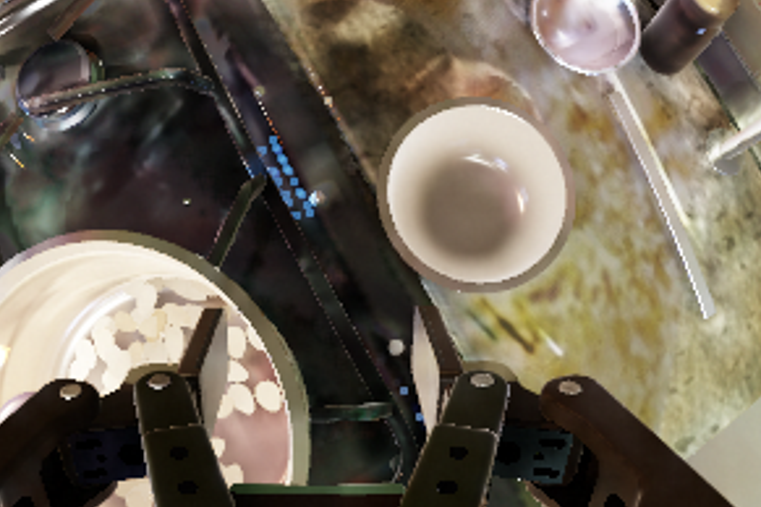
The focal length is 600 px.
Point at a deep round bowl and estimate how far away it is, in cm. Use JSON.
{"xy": [482, 176], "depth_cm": 41.6}
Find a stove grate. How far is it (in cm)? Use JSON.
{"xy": [278, 205], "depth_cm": 39.2}
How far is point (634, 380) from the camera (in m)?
0.372
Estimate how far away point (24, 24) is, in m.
0.485
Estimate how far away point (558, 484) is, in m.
0.113
